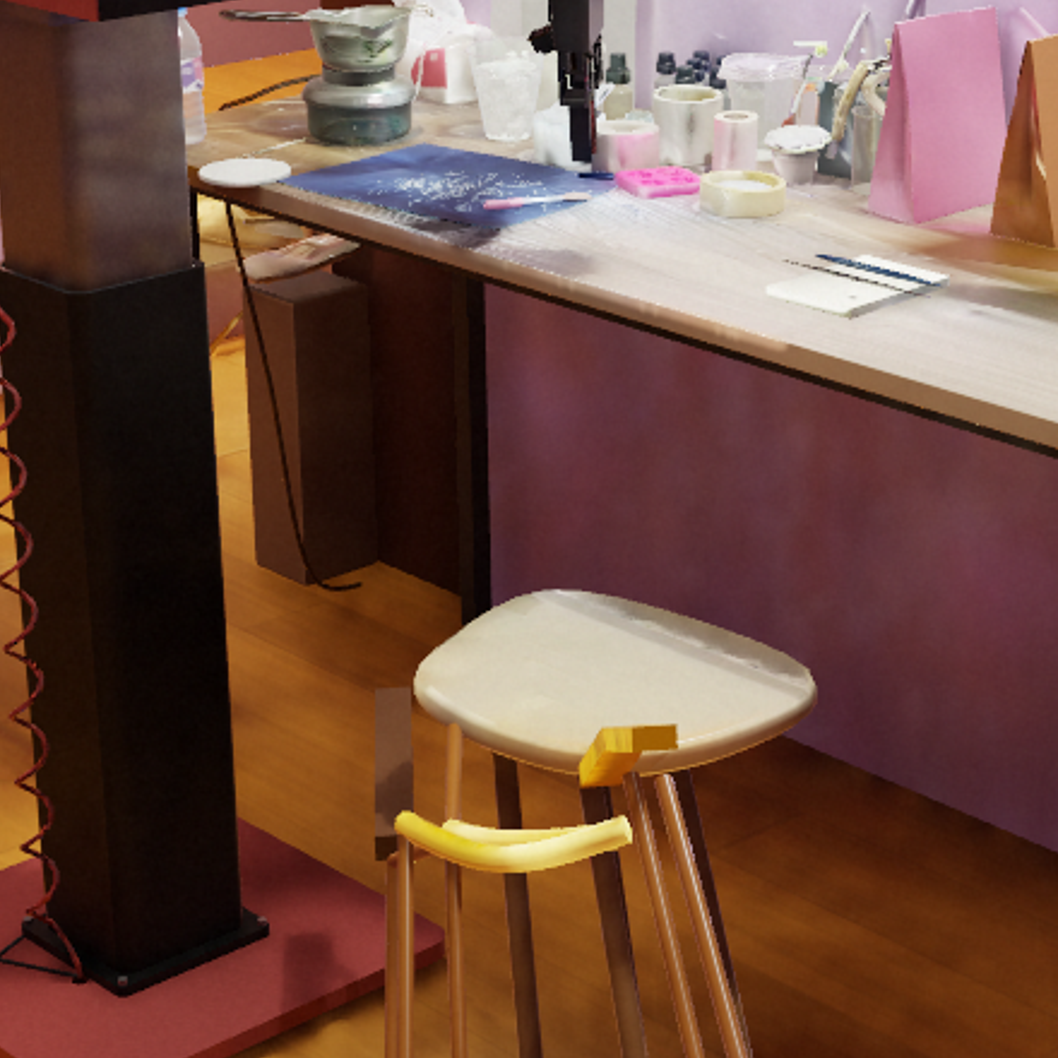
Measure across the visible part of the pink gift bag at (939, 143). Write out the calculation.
Real size ≈ 22.1 cm
Edge pixels: (929, 220), (959, 12)
Apparent size = √((959 - 929)² + (220 - 12)²) = 210 px
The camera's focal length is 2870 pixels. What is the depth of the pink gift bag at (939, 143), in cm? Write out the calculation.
Depth = focal length × real size / apparent size = 2870 × 22.1 / 210 = 302.0 cm
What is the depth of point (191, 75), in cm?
332.0
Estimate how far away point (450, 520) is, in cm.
400.8
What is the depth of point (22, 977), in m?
2.97
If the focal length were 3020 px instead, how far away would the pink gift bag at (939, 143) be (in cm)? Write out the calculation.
Depth = focal length × real size / apparent size = 3020 × 22.1 / 210 = 317.8 cm
